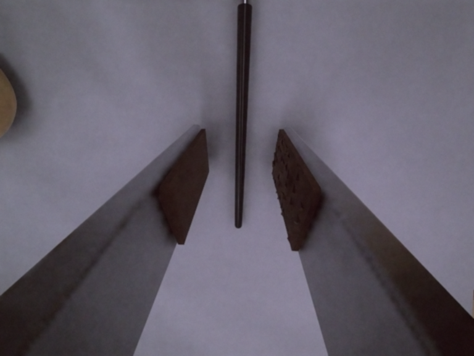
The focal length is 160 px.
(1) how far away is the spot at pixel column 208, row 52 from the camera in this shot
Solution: 73 millimeters
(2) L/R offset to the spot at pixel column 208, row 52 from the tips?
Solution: Left by 15 millimeters
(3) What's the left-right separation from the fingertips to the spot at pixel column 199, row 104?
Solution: Left by 21 millimeters
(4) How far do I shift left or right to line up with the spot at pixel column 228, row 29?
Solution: Left by 6 millimeters
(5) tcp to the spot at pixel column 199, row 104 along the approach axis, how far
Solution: 10 millimeters
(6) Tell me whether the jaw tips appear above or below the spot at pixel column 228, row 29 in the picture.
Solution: Below
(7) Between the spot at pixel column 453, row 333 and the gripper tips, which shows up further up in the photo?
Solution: The gripper tips
